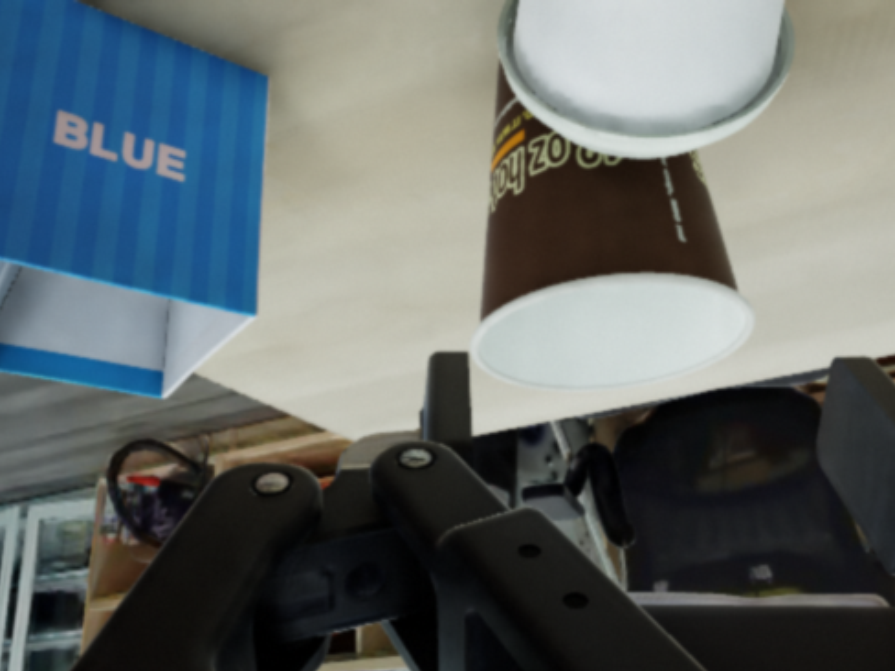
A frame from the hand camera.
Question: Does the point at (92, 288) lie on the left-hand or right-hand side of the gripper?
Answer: Pretty sure it's left.

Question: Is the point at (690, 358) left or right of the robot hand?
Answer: For the point at (690, 358), it's right.

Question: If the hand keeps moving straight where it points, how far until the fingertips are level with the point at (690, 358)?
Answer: The point at (690, 358) is 5.2 inches ahead.

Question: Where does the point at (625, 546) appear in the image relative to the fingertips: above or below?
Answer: In the image, the point at (625, 546) is below the fingertips.

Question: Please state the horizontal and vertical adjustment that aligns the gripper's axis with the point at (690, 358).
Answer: Move 1.6 inches to the right and 2.1 inches down.

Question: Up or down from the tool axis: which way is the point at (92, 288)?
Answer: For pointing at the point at (92, 288), the required vertical shift in the gripper's frame is down.

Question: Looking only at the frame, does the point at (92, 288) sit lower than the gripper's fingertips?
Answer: No.

